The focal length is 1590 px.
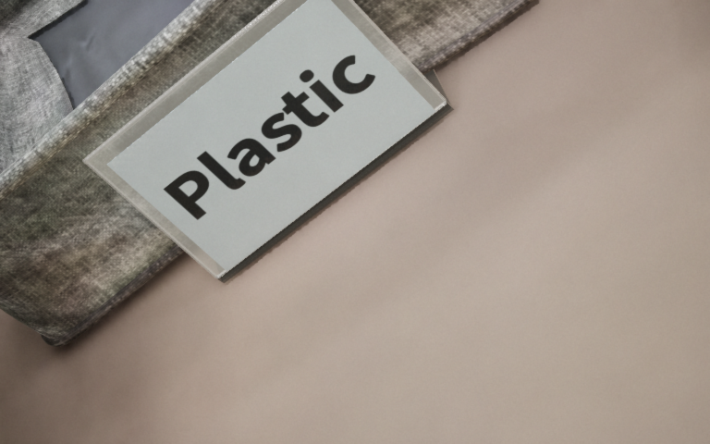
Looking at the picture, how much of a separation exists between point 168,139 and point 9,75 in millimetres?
222

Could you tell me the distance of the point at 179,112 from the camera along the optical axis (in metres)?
0.624

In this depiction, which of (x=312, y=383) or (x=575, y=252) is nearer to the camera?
(x=575, y=252)

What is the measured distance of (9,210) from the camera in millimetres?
642

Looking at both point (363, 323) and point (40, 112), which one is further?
point (40, 112)

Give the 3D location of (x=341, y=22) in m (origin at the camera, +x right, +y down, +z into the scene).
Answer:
(-0.005, -0.077, 0.609)

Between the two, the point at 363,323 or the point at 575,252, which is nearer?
the point at 575,252

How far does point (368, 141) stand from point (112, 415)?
16.4 cm

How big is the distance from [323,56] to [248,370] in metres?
0.131

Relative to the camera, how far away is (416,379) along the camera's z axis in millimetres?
592

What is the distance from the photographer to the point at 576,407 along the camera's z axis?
546mm

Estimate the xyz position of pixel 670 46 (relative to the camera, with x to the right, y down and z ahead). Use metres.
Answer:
(0.117, -0.065, 0.588)

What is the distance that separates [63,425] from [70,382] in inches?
0.80

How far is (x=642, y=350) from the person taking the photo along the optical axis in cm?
54.1

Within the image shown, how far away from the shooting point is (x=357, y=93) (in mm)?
627

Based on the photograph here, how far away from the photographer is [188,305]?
0.680 m

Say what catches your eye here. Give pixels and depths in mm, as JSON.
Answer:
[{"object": "plastic sign", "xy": [246, 192], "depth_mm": 646}]

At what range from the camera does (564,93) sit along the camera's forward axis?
23.94 inches
